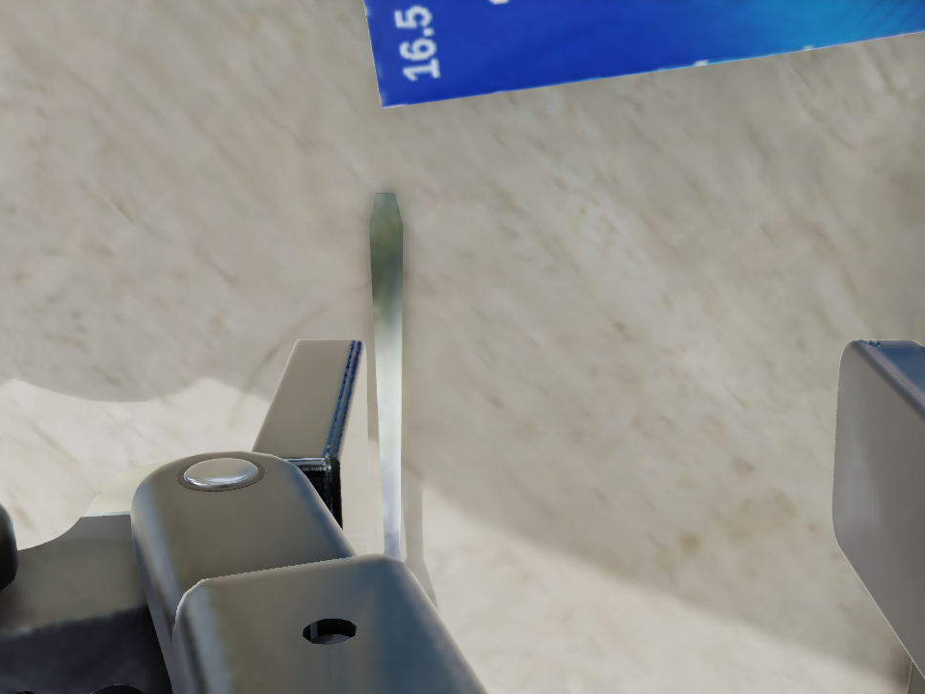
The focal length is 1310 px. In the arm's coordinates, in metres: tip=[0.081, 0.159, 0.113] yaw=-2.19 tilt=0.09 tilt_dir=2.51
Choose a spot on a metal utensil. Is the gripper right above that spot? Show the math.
Metal utensil: at (388, 253)
Spot straight below the gripper: (519, 101)
Gap right in the image ≈ -0.029 m
Gap up in the image ≈ -0.034 m
Image right, in the arm's axes = (cos(yaw), sin(yaw)) = (cos(-2.19), sin(-2.19)) = (-0.580, -0.814)
Image up, in the arm's axes = (-sin(yaw), cos(yaw)) = (0.814, -0.580)
Move = gap right × image right + gap up × image up = -0.029 × (-0.580, -0.814) + (-0.034) × (0.814, -0.580) = (-0.011, 0.043) m
Target = tip + move = (0.081, 0.159) + (-0.011, 0.043) = (0.070, 0.202) m
Length of the move = √((-0.011)² + 0.043²) = 0.044 m
Lined up (within 0.02 m)? 0.044 ≥ 0.02, so no
